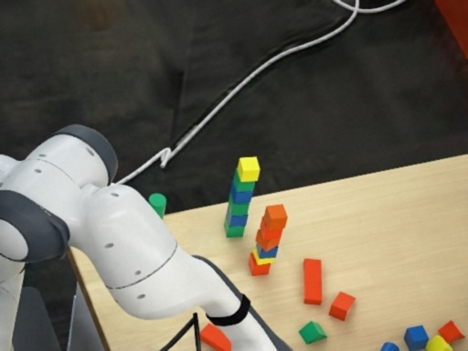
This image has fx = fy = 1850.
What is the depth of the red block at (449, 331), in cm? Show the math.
Actual size ~ 3.2 cm
Endpoints: (445, 325), (456, 340)
Size in pixels = sqrt((456 - 445)**2 + (340 - 325)**2) = 19 px
Depth = focal length * actual size / size in pixels = 1850 * 3.2 / 19 = 311.6 cm
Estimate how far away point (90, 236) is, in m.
2.38
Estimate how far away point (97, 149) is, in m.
2.45
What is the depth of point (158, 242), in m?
2.39
